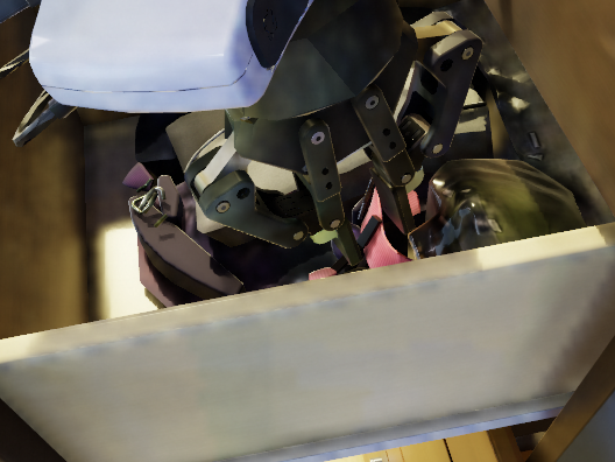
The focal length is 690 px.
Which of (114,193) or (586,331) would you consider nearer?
(586,331)

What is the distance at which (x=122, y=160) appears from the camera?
52.2 centimetres

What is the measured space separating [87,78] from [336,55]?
8.7cm

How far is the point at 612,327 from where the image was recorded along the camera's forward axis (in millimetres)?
337

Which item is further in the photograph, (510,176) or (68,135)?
(68,135)

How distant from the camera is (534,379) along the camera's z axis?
37.4 centimetres

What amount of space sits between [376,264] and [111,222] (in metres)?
0.206

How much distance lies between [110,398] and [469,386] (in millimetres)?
184

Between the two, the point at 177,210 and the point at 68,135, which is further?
the point at 68,135

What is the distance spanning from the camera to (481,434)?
45.8 cm

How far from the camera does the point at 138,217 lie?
43.8 centimetres

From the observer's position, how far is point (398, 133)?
0.295 meters

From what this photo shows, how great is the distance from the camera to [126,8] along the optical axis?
0.546ft

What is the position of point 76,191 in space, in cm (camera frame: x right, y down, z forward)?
(-16.3, -2.8, 47.7)

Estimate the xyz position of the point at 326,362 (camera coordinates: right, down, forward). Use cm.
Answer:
(0.8, 5.8, 30.7)

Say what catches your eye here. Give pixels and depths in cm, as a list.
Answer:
- purple strap (136,180): 45.7 cm

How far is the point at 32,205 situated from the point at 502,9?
25.5 cm

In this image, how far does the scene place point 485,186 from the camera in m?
0.381
